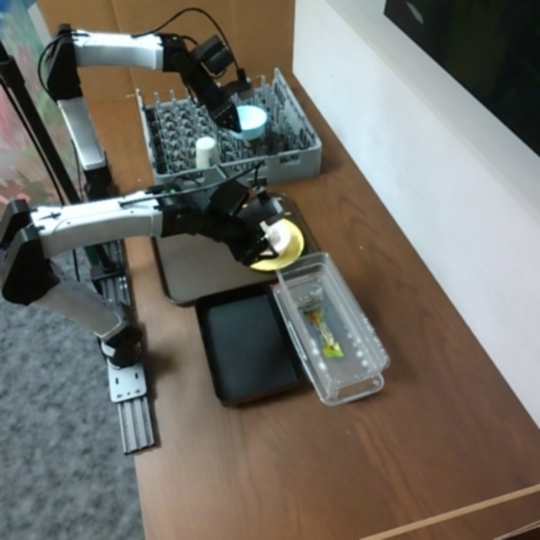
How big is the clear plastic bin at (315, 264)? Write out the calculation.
True size ≈ 32.6 cm
Opposite edges: (301, 256), (363, 388)
Size in pixels = sqrt((363 - 301)^2 + (388 - 256)^2) = 146 px
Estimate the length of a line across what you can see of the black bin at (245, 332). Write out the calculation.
True size ≈ 18.6 cm
Opposite edges: (205, 354), (286, 331)
Size in pixels = sqrt((286 - 205)^2 + (354 - 331)^2) = 84 px
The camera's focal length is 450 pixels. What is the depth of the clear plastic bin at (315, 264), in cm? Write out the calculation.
Distance from the camera = focal length * true size / size in pixels = 450 * 32.6 / 146 = 100.5 cm
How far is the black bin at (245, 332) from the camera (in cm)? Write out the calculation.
Distance from the camera = focal length * true size / size in pixels = 450 * 18.6 / 84 = 99.6 cm
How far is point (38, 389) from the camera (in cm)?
176.0
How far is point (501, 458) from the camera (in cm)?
88.1
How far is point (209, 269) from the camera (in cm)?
116.1
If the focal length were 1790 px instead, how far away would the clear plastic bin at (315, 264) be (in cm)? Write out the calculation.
Distance from the camera = focal length * true size / size in pixels = 1790 * 32.6 / 146 = 399.7 cm
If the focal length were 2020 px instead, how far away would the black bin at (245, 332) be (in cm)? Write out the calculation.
Distance from the camera = focal length * true size / size in pixels = 2020 * 18.6 / 84 = 447.3 cm
